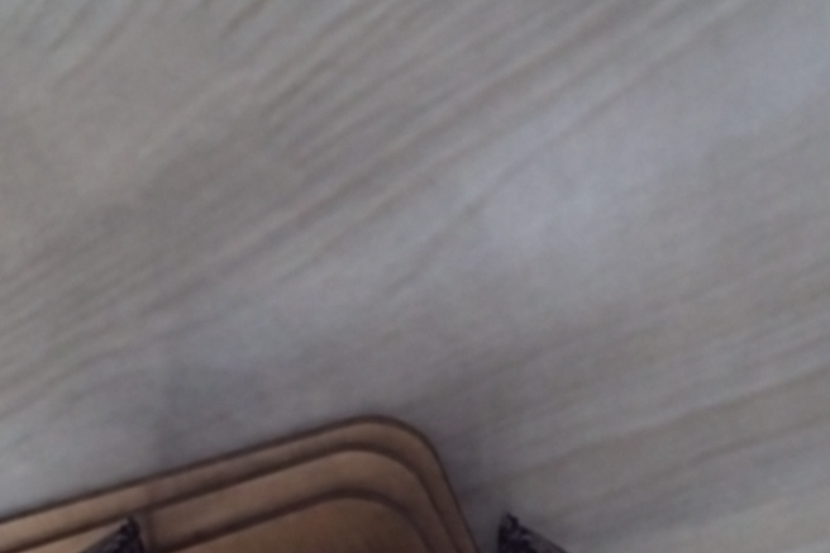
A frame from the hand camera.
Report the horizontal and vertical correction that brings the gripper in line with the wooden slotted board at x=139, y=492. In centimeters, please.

Left by 4.6 cm, up by 1.0 cm.

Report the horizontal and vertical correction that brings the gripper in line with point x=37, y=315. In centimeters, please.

Left by 6.6 cm, up by 5.6 cm.

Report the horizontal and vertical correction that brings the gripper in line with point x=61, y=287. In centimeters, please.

Left by 5.9 cm, up by 6.3 cm.

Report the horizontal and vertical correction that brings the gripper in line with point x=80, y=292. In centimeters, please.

Left by 5.5 cm, up by 6.2 cm.

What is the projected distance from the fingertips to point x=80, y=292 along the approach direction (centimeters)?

0.7 cm.

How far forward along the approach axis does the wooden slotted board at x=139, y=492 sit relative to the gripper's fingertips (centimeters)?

0.7 cm.

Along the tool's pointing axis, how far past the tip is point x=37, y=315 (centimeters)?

0.9 cm.

